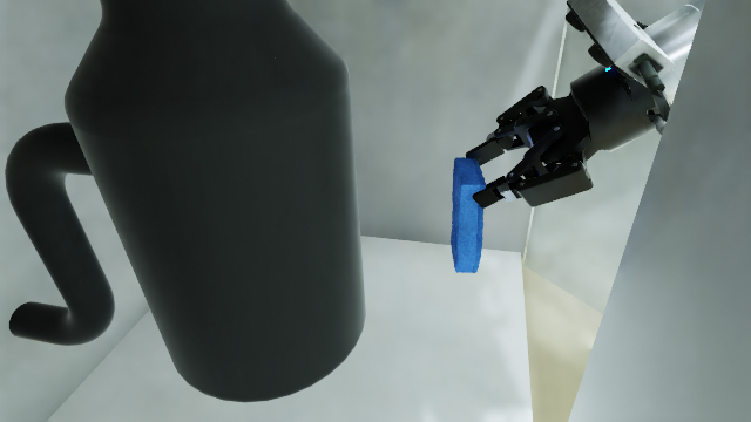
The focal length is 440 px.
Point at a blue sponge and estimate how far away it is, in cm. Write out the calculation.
Pixel: (472, 250)
Edge pixels: (465, 272), (470, 159)
Size in pixels = sqrt((470 - 465)^2 + (272 - 159)^2) = 113 px
Actual size ≈ 12.4 cm
Depth = focal length * actual size / size in pixels = 440 * 12.4 / 113 = 48.3 cm
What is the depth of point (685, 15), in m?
0.340
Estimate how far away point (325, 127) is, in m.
0.251
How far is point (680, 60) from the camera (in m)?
0.335
